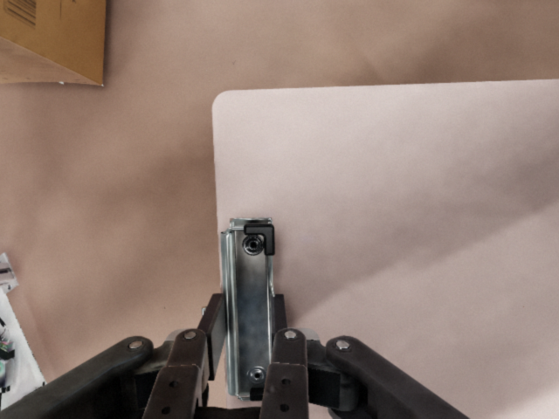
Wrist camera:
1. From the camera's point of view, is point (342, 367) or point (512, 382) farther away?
point (512, 382)
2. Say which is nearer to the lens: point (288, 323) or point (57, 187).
point (288, 323)
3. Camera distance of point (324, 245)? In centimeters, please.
15.4
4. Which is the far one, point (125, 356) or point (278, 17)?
point (278, 17)
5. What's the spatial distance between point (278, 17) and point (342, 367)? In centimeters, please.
55.5
